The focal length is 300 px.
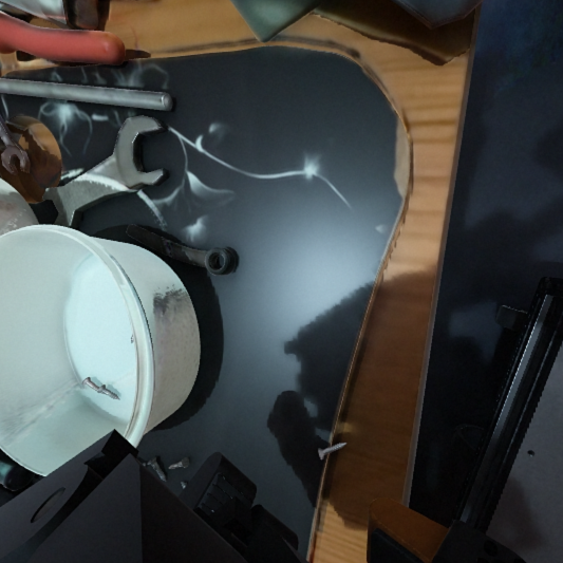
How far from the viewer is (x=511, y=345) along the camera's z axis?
2.478ft

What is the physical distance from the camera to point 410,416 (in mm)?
164

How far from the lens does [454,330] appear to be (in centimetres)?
80.2

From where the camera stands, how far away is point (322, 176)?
16.1 centimetres

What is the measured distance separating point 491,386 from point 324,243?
0.879m

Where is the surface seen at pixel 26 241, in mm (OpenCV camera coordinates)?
(-148, -24, 183)

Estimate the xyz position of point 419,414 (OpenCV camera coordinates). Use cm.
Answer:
(8.2, 7.9, 17.1)

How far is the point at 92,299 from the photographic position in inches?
8.86

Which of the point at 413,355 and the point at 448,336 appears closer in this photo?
the point at 413,355

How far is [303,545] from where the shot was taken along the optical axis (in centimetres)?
18.1

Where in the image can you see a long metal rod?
(156,104)

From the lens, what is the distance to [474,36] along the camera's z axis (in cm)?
14.9

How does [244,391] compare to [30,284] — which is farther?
[30,284]

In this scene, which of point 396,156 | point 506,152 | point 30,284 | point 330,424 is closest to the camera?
point 396,156

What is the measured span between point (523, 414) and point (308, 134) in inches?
21.72

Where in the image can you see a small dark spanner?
(176,250)

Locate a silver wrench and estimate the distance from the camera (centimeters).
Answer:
(83, 190), 21.4 centimeters

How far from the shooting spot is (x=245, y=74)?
0.173m

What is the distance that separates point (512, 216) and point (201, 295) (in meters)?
0.869

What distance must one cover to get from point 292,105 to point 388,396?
17.3 cm
